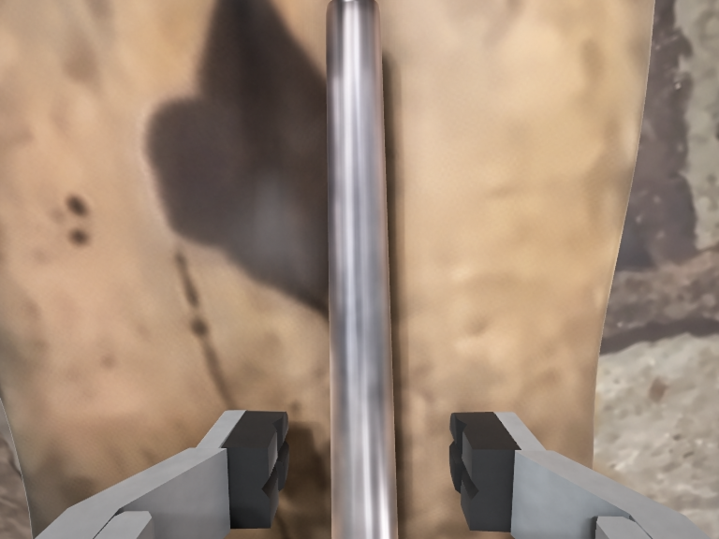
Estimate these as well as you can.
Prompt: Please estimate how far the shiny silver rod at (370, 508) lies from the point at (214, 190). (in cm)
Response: 8.8 centimeters.

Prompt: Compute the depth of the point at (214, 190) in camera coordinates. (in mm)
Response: 89 millimeters.

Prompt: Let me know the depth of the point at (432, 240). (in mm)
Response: 85 millimeters.

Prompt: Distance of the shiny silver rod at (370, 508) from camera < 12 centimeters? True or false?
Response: True.

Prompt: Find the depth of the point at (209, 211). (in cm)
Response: 8.8 centimeters.

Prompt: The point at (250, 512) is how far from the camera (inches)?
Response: 2.7 inches.

